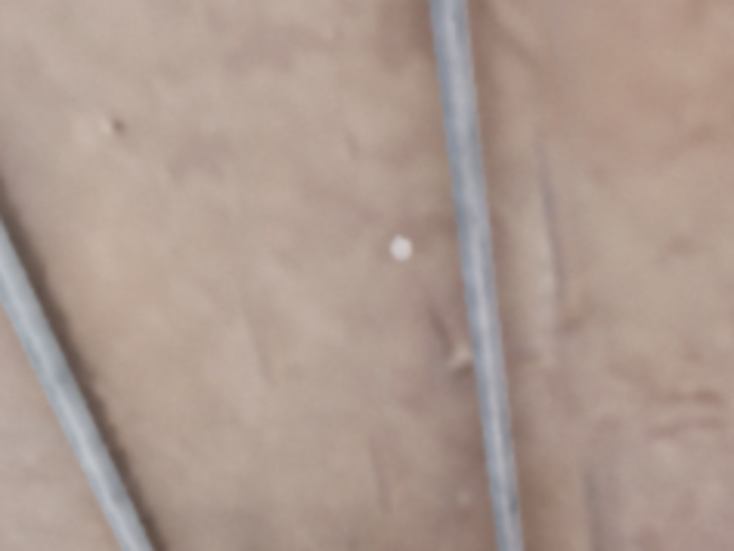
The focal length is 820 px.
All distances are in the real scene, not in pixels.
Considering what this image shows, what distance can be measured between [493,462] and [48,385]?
13.9cm

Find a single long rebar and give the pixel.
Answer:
(453, 41)

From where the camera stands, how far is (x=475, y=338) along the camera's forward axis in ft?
0.744

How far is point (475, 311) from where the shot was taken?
222 mm

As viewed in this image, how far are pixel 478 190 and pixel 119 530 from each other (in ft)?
0.614

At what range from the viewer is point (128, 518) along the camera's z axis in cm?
31.4

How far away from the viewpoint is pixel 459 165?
0.203 meters

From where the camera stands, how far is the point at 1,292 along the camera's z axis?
27.5 centimetres

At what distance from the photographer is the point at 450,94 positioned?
0.195 meters

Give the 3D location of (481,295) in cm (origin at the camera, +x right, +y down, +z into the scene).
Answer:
(3.2, 0.5, 21.9)

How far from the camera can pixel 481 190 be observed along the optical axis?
206 mm

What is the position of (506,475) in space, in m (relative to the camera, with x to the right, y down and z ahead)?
(0.043, 0.061, 0.247)

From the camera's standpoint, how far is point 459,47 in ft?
0.623
